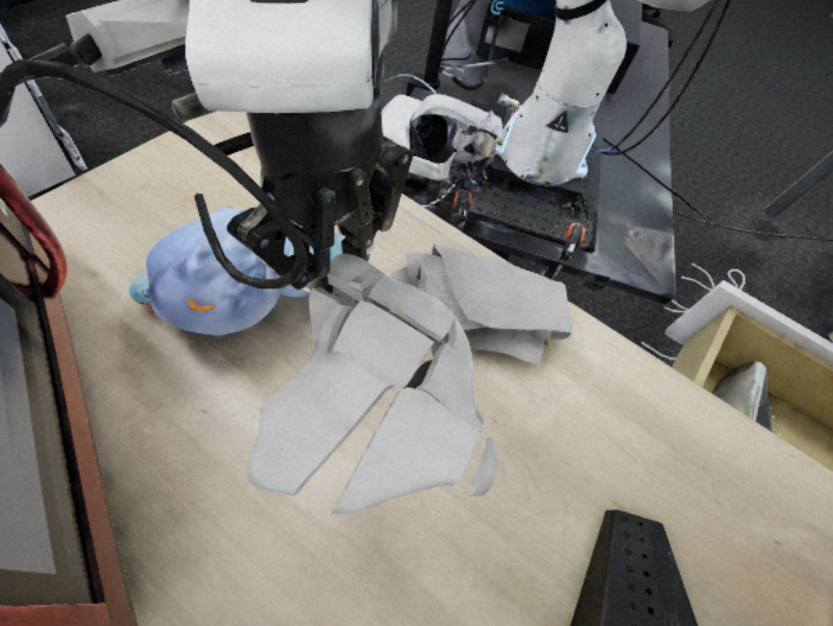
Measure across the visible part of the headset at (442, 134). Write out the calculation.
Real span ≈ 14.7 cm
Edge pixels: (442, 94), (442, 179)
Span in the image = 179 − 94 = 85 px
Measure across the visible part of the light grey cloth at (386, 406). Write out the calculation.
Real span ≈ 13.1 cm
Edge pixels: (302, 370), (475, 444)
Span in the image = √((475 − 302)² + (444 − 370)²) = 188 px
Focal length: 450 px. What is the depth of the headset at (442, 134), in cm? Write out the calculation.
Distance = focal length × real span ÷ span in the image = 450 × 14.7 ÷ 85 = 77.8 cm
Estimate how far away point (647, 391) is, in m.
0.555
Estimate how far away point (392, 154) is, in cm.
30.1
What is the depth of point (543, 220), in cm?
84.2
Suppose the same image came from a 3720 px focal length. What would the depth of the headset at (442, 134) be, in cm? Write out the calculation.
Distance = focal length × real span ÷ span in the image = 3720 × 14.7 ÷ 85 = 643.3 cm
